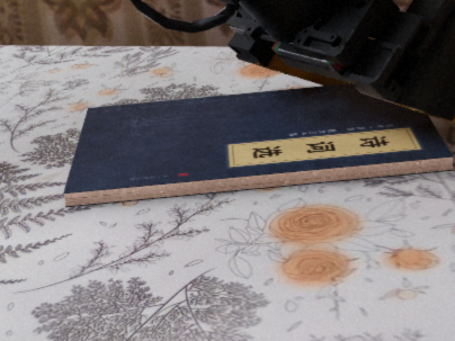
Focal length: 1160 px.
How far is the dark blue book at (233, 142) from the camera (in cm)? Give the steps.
Physical size ≈ 18.4 cm
Edge pixels: (73, 158), (433, 124)
Size in pixels = √((433 - 73)² + (158 - 124)²) = 362 px
Distance = focal length × physical size / size in pixels = 1160 × 18.4 / 362 = 59.0 cm
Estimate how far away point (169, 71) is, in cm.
75.4
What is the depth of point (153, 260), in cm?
48.4
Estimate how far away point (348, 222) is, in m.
0.51
